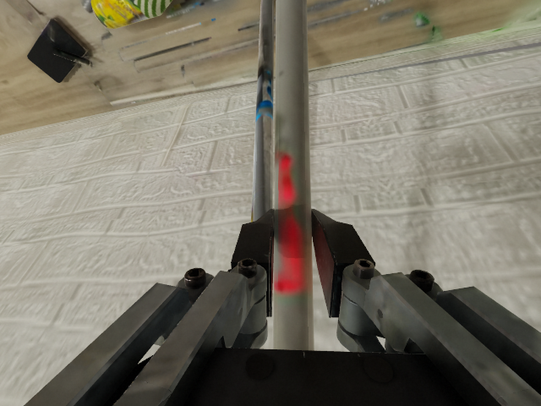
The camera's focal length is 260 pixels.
The distance separating the spot at (x=65, y=51) and the black slab near (x=50, y=46) is roughly 3.3 cm.
The distance separating the spot at (x=444, y=344) and the spot at (x=253, y=262) is roughly 4.2 cm.
The distance separating the spot at (x=224, y=281) and the spot at (x=112, y=27) is roughly 63.0 cm.
The distance separating the spot at (x=296, y=214) and the spot at (x=367, y=320) is roughly 6.0 cm.
Seen from the camera, the spot at (x=253, y=262) lies at a depth of 6.8 cm.
